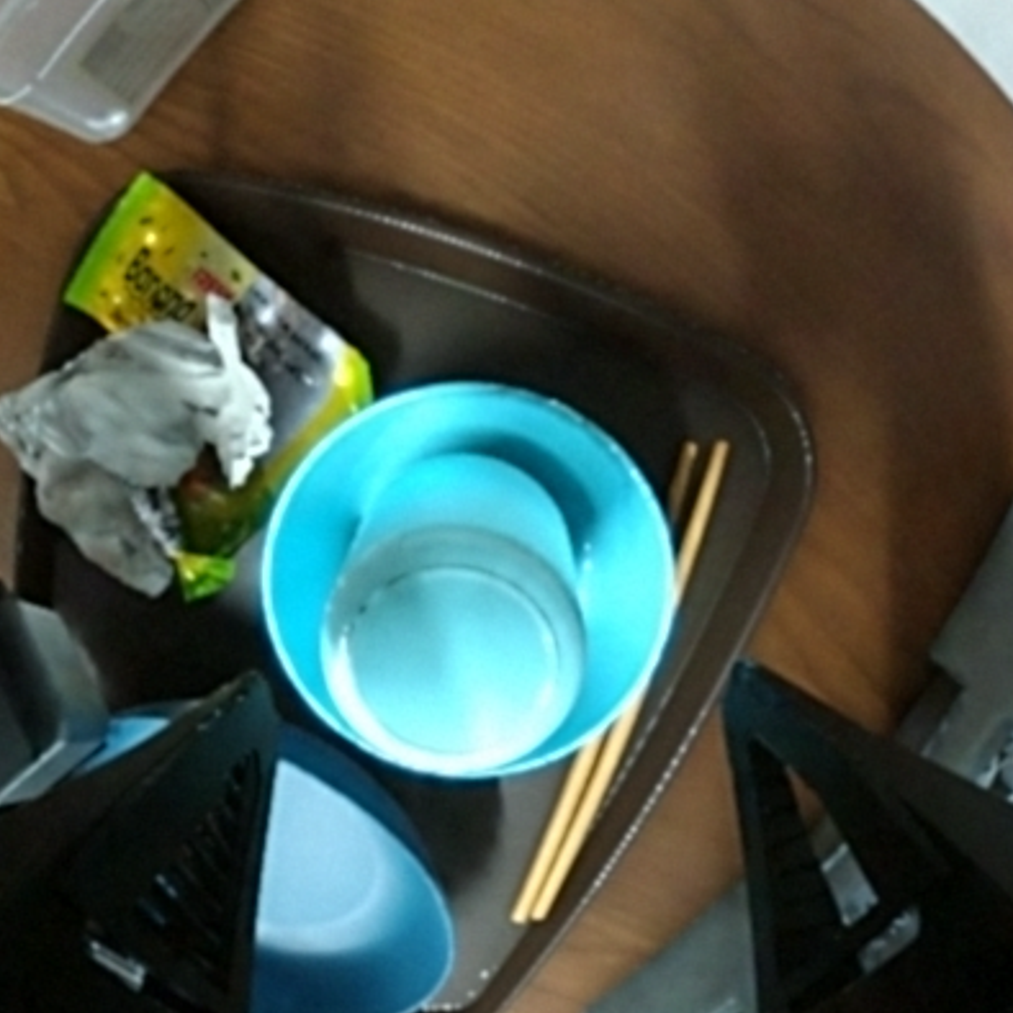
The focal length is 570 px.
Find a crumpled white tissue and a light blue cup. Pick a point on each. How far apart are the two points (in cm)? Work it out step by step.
Crumpled white tissue: at (196, 379), depth ≈ 14.6 cm
Light blue cup: at (453, 623), depth ≈ 11.6 cm
Gap in the image plane ≈ 10.6 cm
Depth gap = 14.6 - 11.6 = 3.0 cm
Distance = sqrt(gap in the image plane^2 + depth gap^2) = sqrt(10.6^2 + 3.0^2) = 11.0 cm
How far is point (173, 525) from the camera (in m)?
0.163
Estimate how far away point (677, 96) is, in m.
0.157
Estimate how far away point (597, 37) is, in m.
0.148
